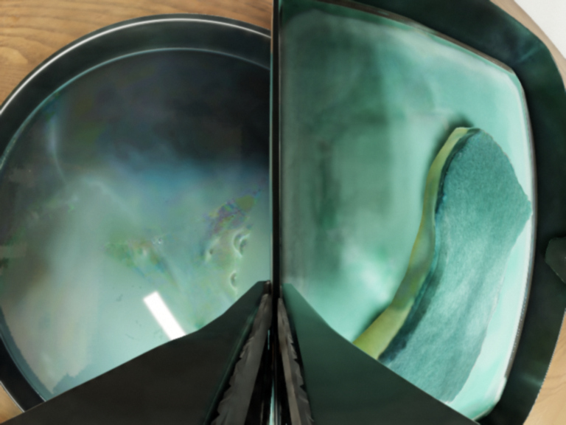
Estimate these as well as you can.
How far away does point (x=372, y=301) sit from the point where this was shot? Answer in meters. Number only.
0.106
Tell me the distance from the viewpoint to point (x=61, y=356). Answer in meters. Number only.
0.143
In three-dimensional space, how far apart are point (x=511, y=326) and point (x=394, y=125)? Answer in meters. Number only.
0.156
What is the distance between the camera and point (x=153, y=10)? Answer in meters. Number only.
0.155
Which object, point (x=394, y=125) or point (x=231, y=215), has more distance to the camera?
point (x=231, y=215)
From where this photo was taken, how far away is point (x=119, y=263)? Answer in meters. Number only.
0.154
